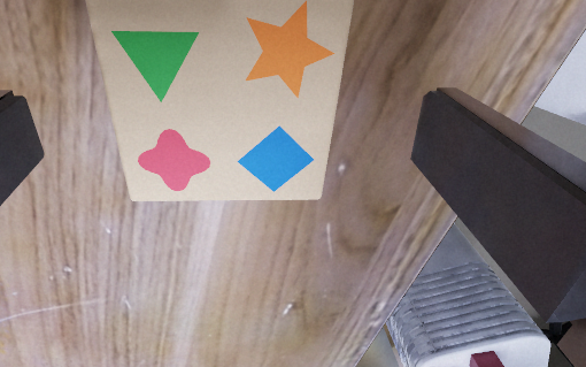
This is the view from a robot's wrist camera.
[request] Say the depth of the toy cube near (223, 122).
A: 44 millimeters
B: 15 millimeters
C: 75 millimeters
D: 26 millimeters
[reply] C
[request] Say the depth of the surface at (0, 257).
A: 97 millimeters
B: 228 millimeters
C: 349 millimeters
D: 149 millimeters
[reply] D
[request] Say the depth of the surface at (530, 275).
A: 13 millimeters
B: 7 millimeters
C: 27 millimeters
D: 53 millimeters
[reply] D
